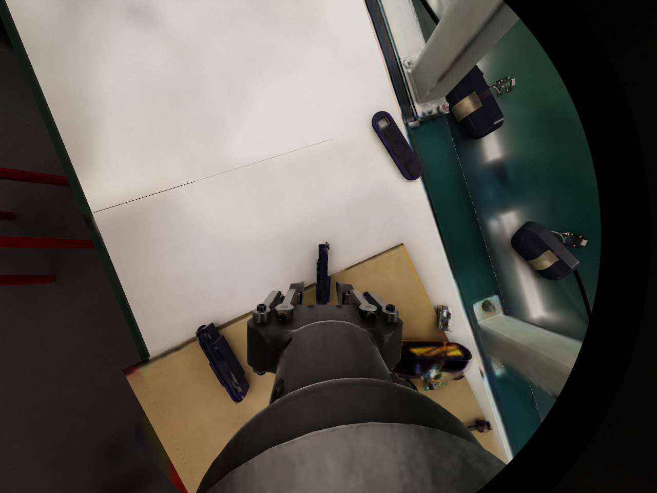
Between the dark cover plate near (391, 138) and point (505, 278), the nearer to the camera turns out to be the dark cover plate near (391, 138).
From the viewpoint of this photo, point (450, 8) is 181 mm away.
Relative to the camera, point (36, 478) sits at a depth of 925 mm.
